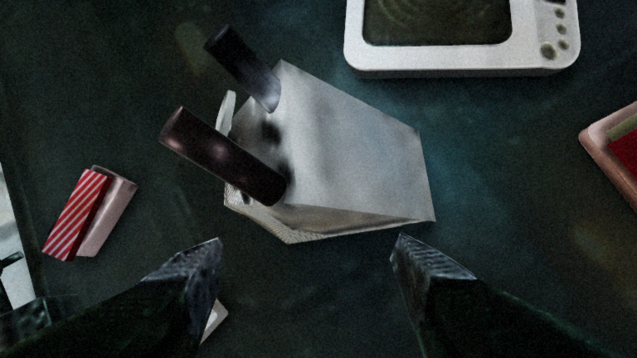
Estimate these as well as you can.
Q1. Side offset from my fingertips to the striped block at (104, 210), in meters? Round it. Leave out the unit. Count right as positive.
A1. -0.17

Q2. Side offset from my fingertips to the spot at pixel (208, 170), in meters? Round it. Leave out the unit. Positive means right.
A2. -0.04

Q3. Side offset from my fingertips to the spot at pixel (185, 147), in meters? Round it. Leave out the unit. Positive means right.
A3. -0.05

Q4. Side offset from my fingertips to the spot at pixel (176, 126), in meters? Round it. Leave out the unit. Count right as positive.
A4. -0.05

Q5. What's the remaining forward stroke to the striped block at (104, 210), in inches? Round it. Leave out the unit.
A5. 5

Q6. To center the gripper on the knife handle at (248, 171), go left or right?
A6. left

